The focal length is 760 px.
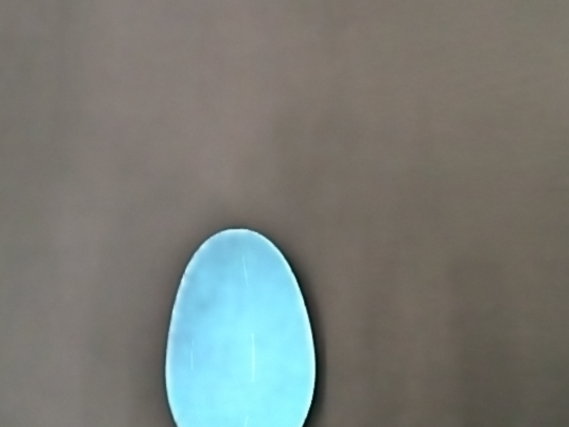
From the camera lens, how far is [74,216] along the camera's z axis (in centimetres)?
19.3

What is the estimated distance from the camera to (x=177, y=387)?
0.565 ft

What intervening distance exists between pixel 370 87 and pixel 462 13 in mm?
34

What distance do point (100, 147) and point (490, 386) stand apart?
0.371ft

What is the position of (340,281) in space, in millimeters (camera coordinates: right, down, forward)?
(14, 17, 186)

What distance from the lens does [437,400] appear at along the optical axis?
6.96 inches

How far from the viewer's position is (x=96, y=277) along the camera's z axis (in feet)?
0.617

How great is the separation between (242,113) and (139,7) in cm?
4.2

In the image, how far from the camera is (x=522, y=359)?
179 mm

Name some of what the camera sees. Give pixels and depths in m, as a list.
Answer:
- blue spoon [225,383]: 0.177 m

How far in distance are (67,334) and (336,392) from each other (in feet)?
0.214

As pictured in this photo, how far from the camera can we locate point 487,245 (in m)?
0.187

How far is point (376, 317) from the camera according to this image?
0.183 m

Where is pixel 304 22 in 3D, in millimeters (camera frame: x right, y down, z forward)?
(5, -52, 206)

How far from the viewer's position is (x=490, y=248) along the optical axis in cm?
18.6
